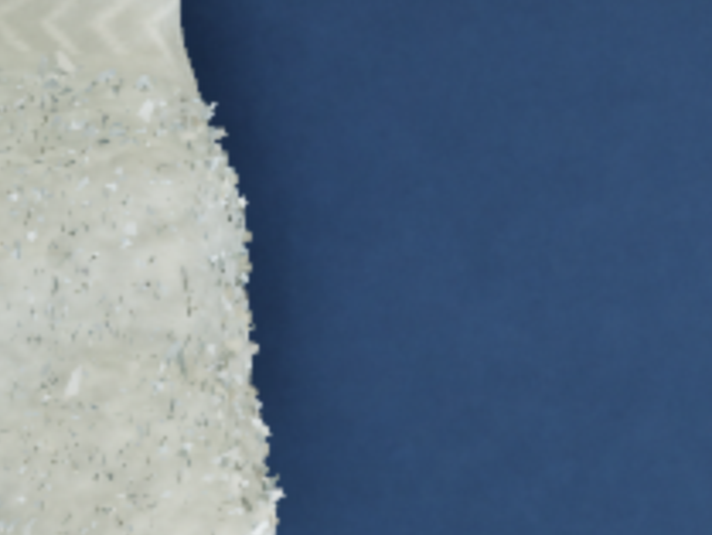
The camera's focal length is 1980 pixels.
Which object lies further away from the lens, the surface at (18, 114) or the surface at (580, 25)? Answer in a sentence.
The surface at (580, 25) sits farther back.
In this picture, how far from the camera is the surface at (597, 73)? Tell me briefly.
Roughly 27.2 cm.
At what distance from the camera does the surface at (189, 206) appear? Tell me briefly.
23.3 cm.
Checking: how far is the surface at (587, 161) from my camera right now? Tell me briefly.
27.2 cm, roughly.
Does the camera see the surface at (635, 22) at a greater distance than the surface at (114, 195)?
Yep.
